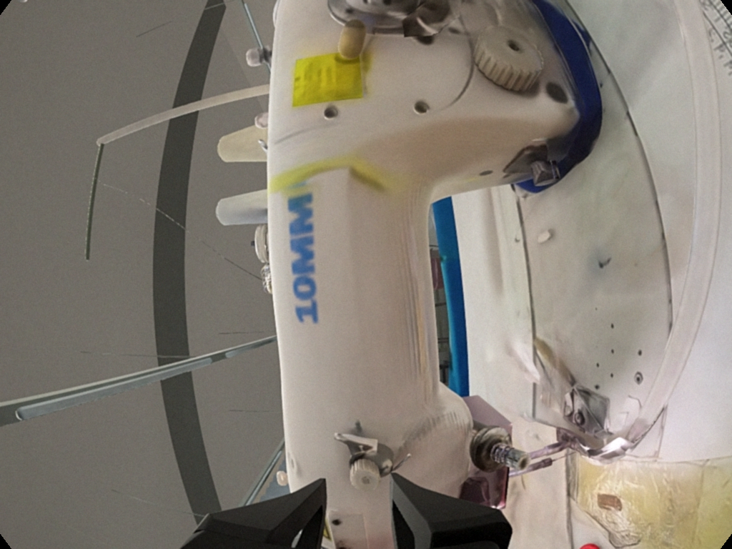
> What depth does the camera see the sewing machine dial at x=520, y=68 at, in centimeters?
13.2
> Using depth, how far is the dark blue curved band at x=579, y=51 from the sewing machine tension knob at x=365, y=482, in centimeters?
30.2
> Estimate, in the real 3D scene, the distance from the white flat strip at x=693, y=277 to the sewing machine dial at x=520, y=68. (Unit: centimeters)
15.2
